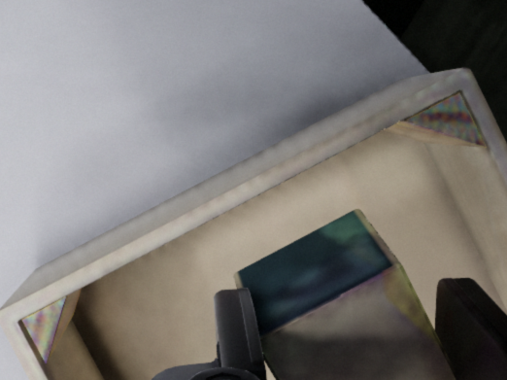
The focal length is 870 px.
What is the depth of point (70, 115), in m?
0.272
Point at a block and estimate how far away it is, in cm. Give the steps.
Position in the image: (348, 317)
Edge pixels: (269, 367), (416, 293)
Size in pixels = √((416 - 269)² + (367 - 293)²) = 165 px
Real size ≈ 2.9 cm
Distance from the camera = focal length · real size / size in pixels = 870 · 2.9 / 165 = 15.3 cm
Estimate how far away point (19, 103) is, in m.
0.272
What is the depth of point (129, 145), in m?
0.273
